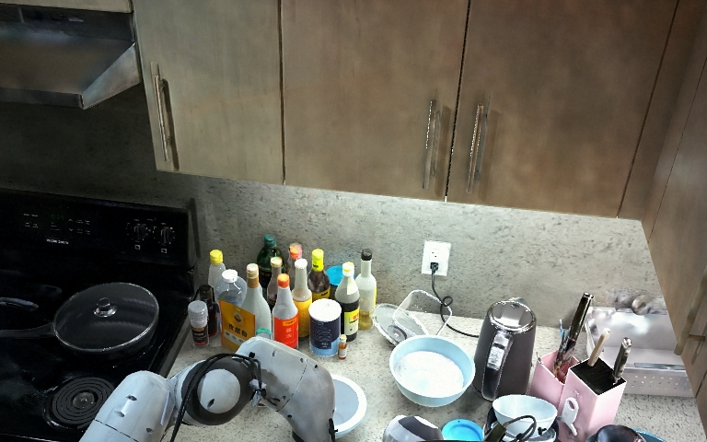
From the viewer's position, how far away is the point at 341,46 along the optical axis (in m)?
1.503

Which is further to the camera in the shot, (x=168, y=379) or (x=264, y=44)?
(x=264, y=44)

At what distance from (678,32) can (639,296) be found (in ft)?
2.895

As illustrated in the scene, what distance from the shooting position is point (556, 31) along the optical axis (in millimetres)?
1427

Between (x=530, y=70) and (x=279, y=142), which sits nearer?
(x=530, y=70)

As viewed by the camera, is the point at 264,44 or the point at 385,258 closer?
the point at 264,44

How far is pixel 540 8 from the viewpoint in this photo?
1406 mm

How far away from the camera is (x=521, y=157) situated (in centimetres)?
158.8

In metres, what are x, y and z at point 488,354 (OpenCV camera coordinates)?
(0.326, 0.324, 1.833)

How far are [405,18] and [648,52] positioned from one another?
0.462 m

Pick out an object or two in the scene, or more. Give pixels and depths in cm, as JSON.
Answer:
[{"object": "dark jar", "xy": [323, 324], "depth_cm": 201.3}, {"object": "glass pan lid", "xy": [87, 318], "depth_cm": 196.9}, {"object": "black handled knife", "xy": [578, 322], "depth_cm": 185.8}]

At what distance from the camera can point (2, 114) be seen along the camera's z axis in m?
2.048

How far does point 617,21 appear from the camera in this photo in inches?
55.15

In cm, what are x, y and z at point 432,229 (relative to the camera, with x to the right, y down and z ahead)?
(21.5, 2.4, 207.3)

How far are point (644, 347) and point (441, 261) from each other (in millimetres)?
629

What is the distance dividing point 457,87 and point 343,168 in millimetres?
311

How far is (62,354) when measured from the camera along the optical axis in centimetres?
199.3

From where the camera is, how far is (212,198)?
2.113m
